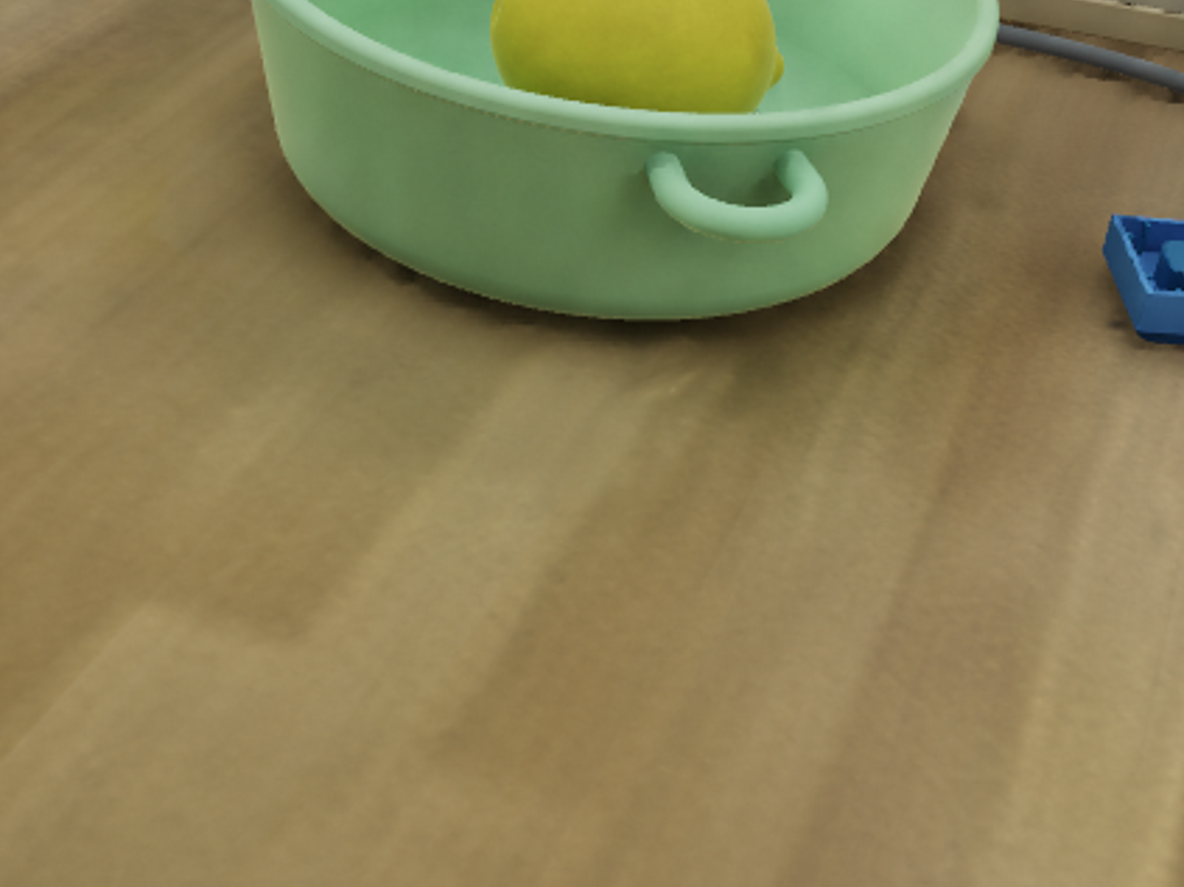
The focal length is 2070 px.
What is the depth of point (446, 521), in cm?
34.3
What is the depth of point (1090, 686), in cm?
33.6
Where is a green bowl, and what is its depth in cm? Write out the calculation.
Position in the image: (505, 216)
Edge pixels: (255, 21), (957, 109)
Size in pixels = sqrt((957 - 255)^2 + (109 - 21)^2) = 707 px
Real size: about 13.4 cm
Distance = focal length * real size / size in pixels = 2070 * 13.4 / 707 = 39.2 cm
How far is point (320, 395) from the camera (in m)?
0.366
